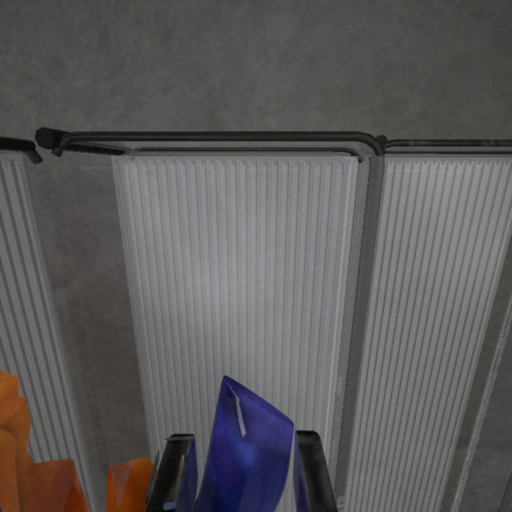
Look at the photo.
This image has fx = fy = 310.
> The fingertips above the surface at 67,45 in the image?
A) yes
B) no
B) no
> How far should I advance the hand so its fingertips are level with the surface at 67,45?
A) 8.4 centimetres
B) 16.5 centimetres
A) 8.4 centimetres
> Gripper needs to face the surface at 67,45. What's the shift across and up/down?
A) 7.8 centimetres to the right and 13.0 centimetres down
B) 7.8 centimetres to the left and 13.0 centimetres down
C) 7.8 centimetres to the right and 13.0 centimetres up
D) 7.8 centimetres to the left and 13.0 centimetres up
D) 7.8 centimetres to the left and 13.0 centimetres up
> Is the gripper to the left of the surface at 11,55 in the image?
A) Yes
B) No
B) No
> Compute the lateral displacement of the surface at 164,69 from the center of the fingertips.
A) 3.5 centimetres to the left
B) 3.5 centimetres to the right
A) 3.5 centimetres to the left
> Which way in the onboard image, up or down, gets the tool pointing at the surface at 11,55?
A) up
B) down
A) up
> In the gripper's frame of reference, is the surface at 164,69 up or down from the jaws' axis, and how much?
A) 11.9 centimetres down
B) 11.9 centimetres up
B) 11.9 centimetres up
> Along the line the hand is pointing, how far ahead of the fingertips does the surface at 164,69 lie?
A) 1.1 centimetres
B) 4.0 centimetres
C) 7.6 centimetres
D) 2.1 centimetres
C) 7.6 centimetres
